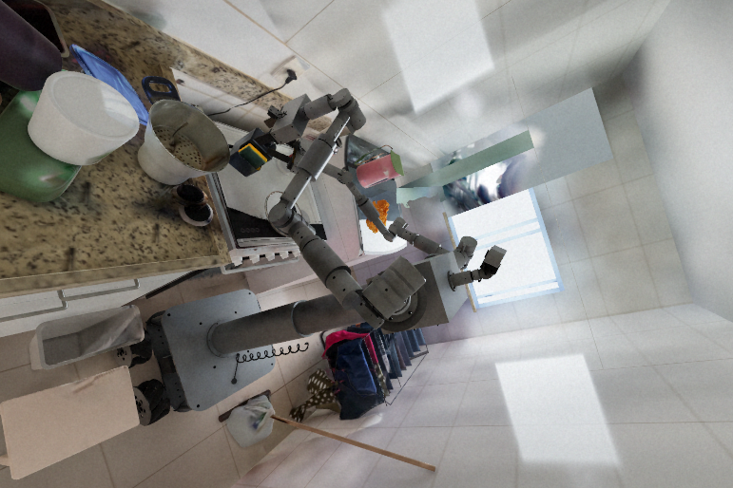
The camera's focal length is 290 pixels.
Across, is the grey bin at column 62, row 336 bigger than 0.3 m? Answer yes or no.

no

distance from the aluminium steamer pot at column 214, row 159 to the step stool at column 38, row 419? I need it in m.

0.979 m

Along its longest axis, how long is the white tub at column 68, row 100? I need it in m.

0.174 m

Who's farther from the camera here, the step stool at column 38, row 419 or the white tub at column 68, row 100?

the step stool

